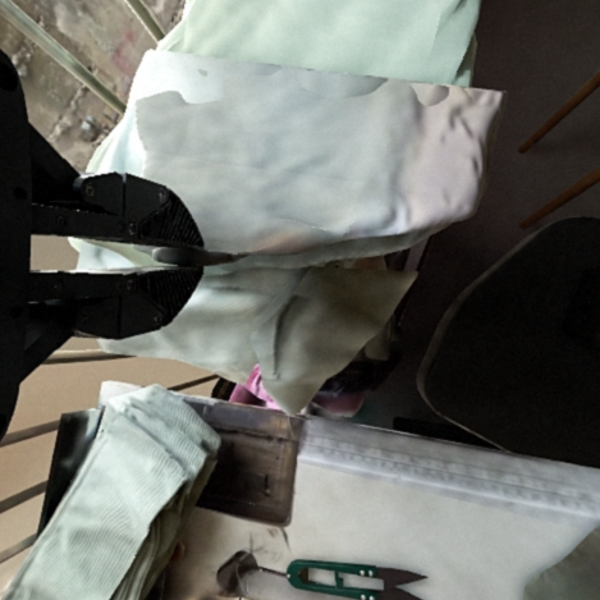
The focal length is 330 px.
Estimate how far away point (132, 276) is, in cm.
12.7
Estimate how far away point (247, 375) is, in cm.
35.3
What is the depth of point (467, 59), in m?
0.270
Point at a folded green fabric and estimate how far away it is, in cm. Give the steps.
Position in the image: (60, 560)
Endpoints: (56, 509), (134, 558)
Span in pixels = √((134 − 56)² + (558 − 509)²) = 92 px
Physical span ≈ 8.6 cm
Depth = focal length × physical span ÷ span in pixels = 330 × 8.6 ÷ 92 = 30.8 cm
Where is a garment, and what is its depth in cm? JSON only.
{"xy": [352, 314], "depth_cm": 24.8}
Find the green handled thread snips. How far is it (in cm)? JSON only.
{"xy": [296, 571], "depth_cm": 31.2}
